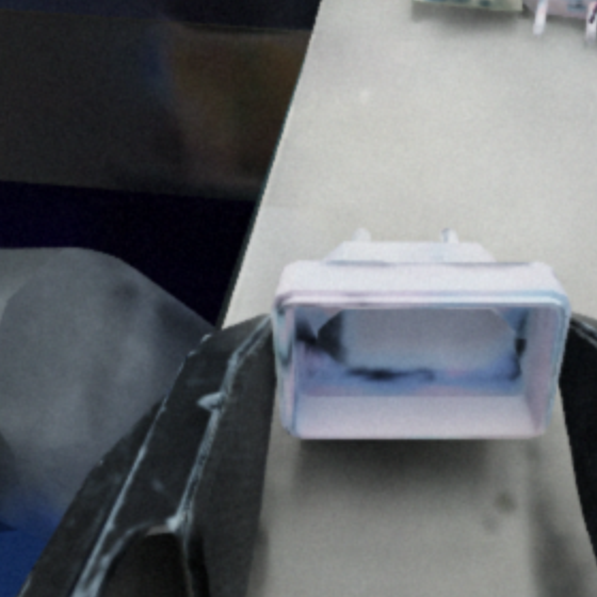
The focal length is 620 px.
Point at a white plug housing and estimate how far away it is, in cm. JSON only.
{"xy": [414, 342], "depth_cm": 11.0}
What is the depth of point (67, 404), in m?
0.192
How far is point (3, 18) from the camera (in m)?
0.508
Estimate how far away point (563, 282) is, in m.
0.149
